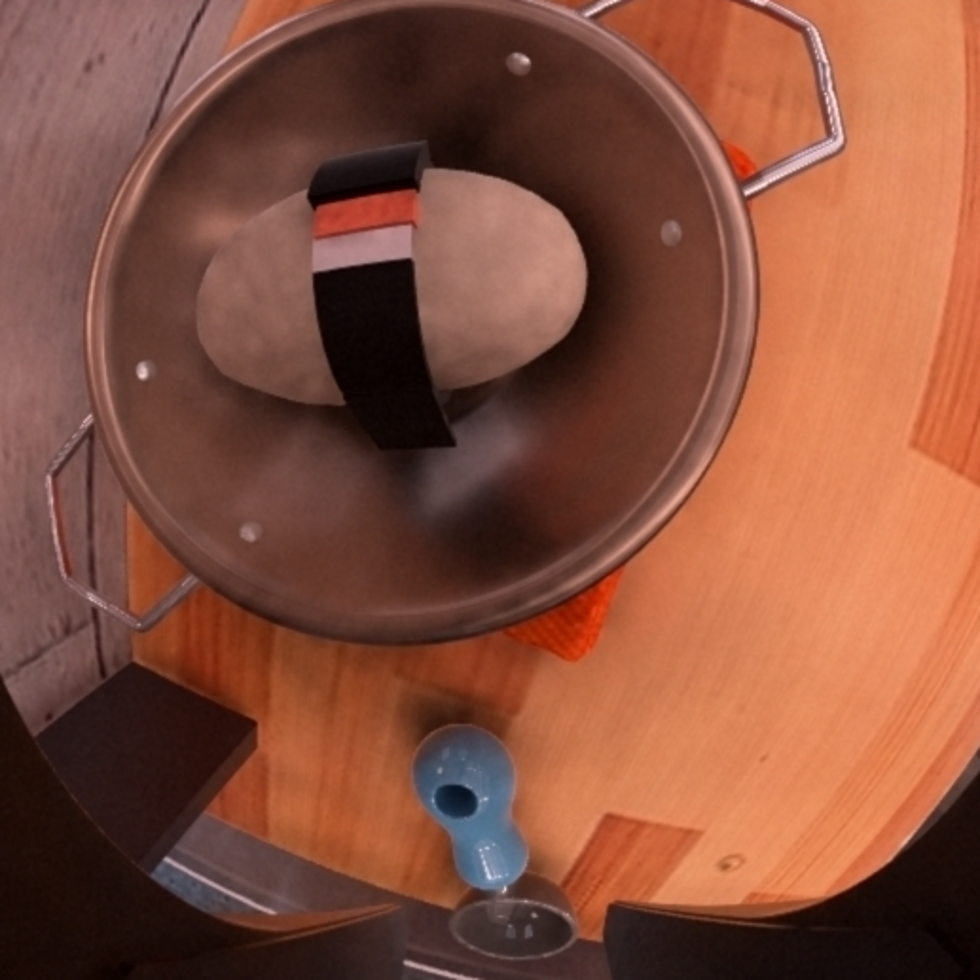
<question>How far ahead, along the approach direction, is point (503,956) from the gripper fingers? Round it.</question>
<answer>Approximately 1 inch.</answer>
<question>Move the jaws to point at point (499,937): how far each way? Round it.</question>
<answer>0 inches left / 2 inches down.</answer>
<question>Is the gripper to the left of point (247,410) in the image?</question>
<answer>Nope.</answer>
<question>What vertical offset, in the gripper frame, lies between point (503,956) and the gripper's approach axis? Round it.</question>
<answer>2 inches down.</answer>
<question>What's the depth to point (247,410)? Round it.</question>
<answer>Approximately 3 inches.</answer>
